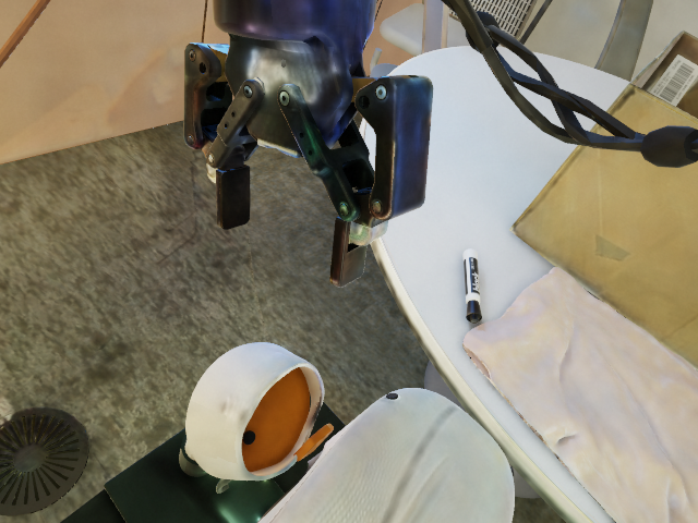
Is the spot at (x=602, y=304) more remote from the camera than the white rounded shell at pixel (x=235, y=427)?
Yep
Roughly how far is the spot at (x=81, y=290) from the white rounded shell at pixel (x=235, y=427) in the actual scene? Answer in a sentence.
Measured in 3D, the distance from the spot at (x=81, y=290) to the white rounded shell at pixel (x=235, y=427) is 114.8 centimetres.
Seen from the camera, which is farther off, the spot at (x=336, y=160) or the spot at (x=678, y=284)? Answer in a sentence.
From the camera's viewpoint, the farther of the spot at (x=336, y=160) and the spot at (x=678, y=284) is the spot at (x=678, y=284).
